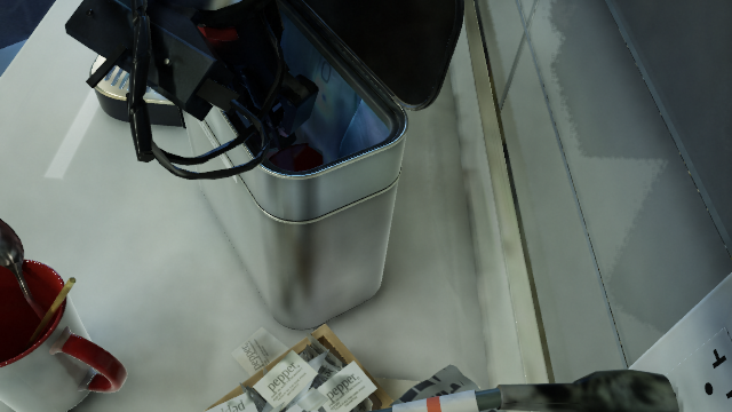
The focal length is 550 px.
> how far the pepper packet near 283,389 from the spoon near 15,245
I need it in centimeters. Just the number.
22.8
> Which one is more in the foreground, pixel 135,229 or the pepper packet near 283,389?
pepper packet near 283,389
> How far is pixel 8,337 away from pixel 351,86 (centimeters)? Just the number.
35.3
